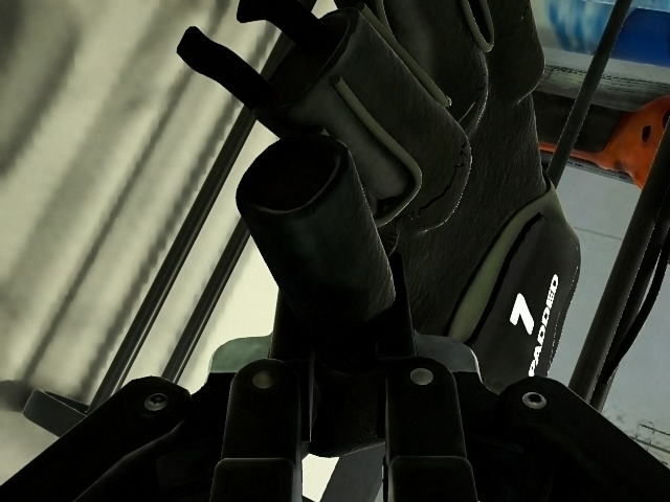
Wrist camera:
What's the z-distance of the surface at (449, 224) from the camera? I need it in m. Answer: approximately 0.197 m
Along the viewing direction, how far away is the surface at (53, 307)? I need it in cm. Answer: approximately 38.8 cm
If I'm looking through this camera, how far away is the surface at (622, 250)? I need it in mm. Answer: approximately 312 mm
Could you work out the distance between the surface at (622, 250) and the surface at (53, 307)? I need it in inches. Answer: approximately 10.3 in
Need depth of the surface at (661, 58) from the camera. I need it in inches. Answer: approximately 23.3 in
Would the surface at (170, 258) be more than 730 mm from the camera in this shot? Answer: nope
